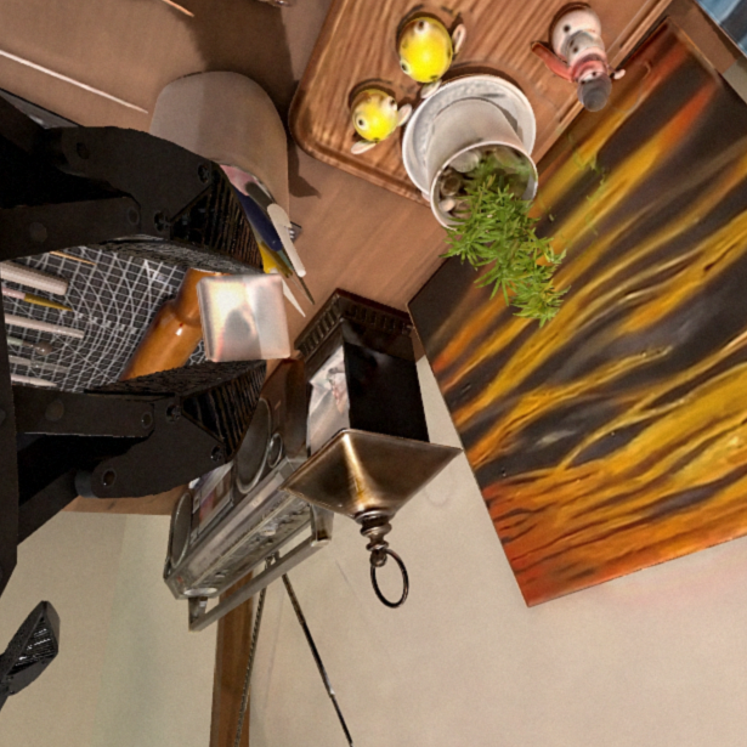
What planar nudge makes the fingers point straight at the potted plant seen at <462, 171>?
7.1 centimeters to the right and 9.0 centimeters up
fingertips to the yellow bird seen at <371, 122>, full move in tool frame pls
1.4 centimeters to the right, 12.0 centimeters up and 13.9 centimeters forward
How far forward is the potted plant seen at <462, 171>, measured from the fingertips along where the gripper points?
14.6 centimeters
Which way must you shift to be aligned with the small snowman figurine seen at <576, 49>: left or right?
Right
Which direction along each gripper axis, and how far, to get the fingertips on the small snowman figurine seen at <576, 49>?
13.7 centimeters to the right, 15.1 centimeters up and 12.8 centimeters forward
